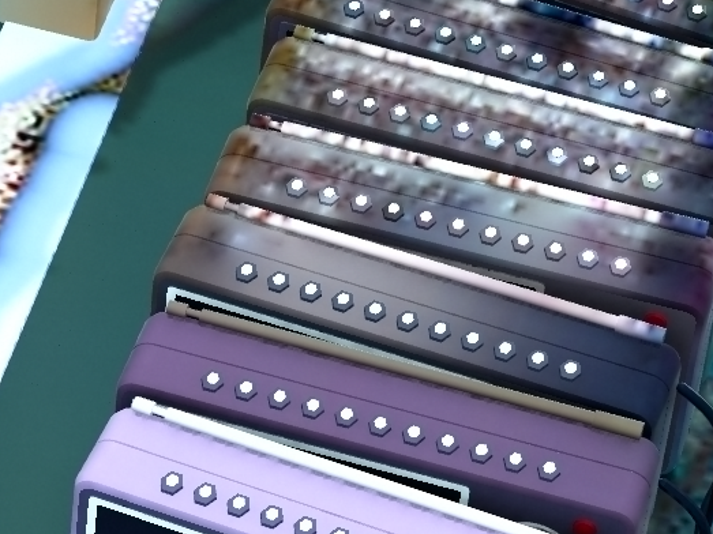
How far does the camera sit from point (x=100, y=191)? Point (x=100, y=191) sits about 5.0 ft away.
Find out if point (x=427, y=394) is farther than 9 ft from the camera no
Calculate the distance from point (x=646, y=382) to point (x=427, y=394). My estimate is 0.2 ft.
